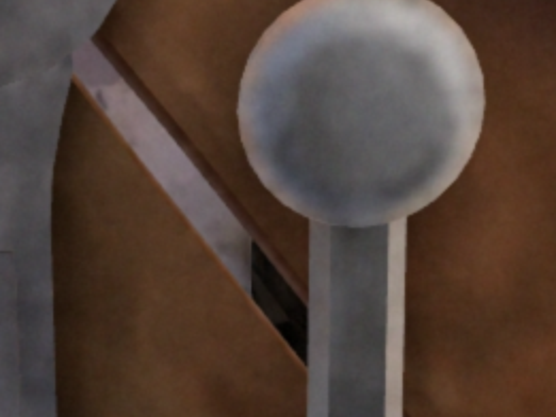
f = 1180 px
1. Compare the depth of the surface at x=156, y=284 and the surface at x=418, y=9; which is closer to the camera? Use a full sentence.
Between the surface at x=156, y=284 and the surface at x=418, y=9, the lens is nearest to the surface at x=418, y=9.
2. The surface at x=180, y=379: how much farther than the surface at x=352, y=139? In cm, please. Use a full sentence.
Relative to the camera, the surface at x=180, y=379 is deeper than the surface at x=352, y=139 by 3.6 centimetres.
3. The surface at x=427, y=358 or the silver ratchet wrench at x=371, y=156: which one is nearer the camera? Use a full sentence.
Checking the surface at x=427, y=358 against the silver ratchet wrench at x=371, y=156, the one with less depth is the silver ratchet wrench at x=371, y=156.
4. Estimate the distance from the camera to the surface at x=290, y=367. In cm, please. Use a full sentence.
From where the picture was taken, the surface at x=290, y=367 is about 13.4 centimetres away.
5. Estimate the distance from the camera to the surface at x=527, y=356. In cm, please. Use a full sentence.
From where the picture was taken, the surface at x=527, y=356 is about 13.9 centimetres away.
